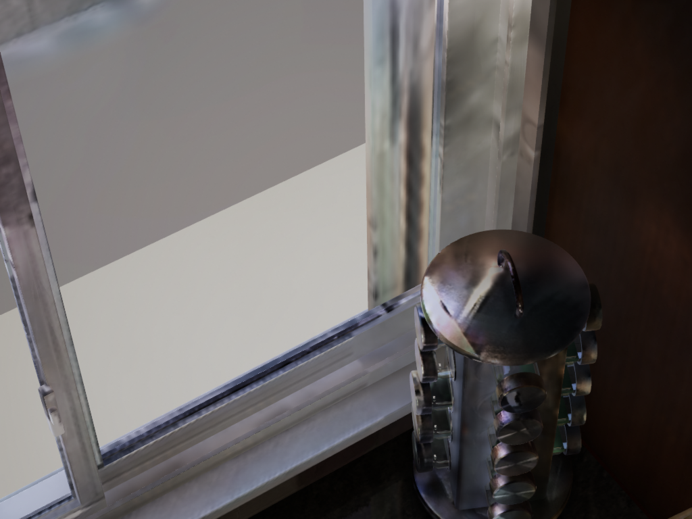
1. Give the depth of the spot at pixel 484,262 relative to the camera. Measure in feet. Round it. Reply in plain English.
It's 5 feet away.
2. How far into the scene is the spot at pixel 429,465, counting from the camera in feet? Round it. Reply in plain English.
Close to 6 feet.
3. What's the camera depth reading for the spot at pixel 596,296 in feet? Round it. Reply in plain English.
I'd estimate 5 feet.
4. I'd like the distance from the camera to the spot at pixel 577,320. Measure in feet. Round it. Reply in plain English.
About 5 feet.
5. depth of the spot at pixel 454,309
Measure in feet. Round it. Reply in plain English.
Its depth is about 5 feet.
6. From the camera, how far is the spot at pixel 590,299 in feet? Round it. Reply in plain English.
I'd say 5 feet.
